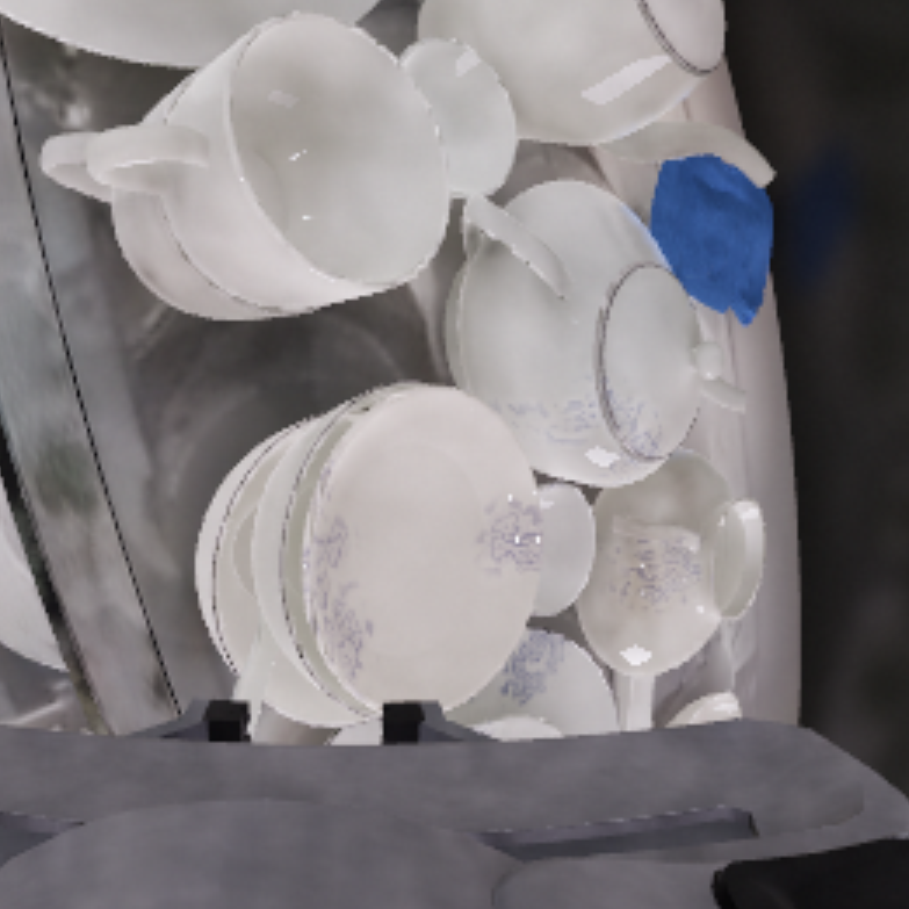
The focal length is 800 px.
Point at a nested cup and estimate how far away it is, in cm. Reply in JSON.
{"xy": [266, 141], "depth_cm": 27.8}
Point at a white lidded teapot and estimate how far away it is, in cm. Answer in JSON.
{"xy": [534, 259], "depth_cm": 29.4}
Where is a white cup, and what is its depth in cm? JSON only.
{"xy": [154, 231], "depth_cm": 23.8}
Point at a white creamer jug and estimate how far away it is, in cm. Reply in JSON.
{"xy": [639, 593], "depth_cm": 40.7}
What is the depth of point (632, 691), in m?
0.48
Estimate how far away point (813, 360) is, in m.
0.61
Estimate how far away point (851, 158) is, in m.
0.53
